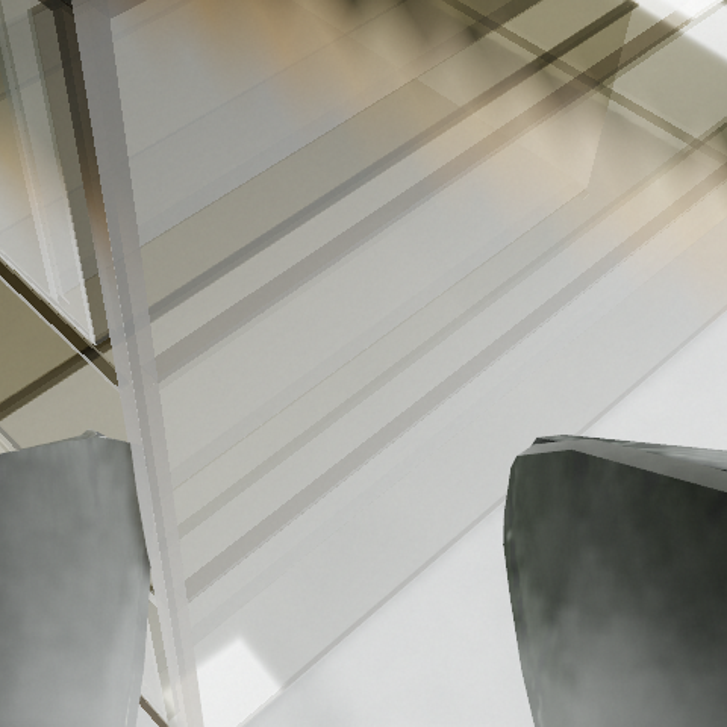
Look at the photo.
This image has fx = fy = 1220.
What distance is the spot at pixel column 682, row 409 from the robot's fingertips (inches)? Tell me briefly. Something like 3.6 inches.
